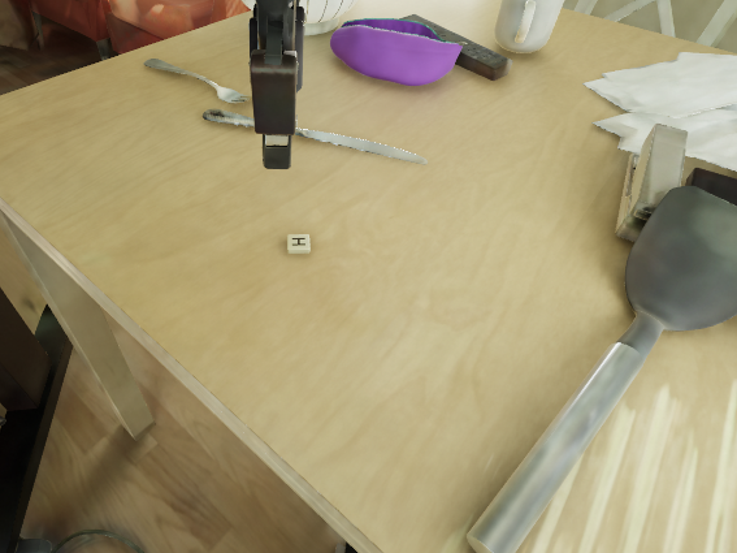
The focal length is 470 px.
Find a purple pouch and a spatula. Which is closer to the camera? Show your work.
Purple pouch: pixel (430, 60), depth ≈ 59.6 cm
Spatula: pixel (685, 245), depth ≈ 37.1 cm
Depths: 37.1 < 59.6
Closer to the camera: spatula
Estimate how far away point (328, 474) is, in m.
0.268
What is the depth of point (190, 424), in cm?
106.0
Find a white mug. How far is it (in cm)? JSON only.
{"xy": [521, 30], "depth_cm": 63.0}
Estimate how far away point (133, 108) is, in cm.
54.3
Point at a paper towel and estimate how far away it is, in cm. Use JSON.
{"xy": [667, 94], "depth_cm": 56.2}
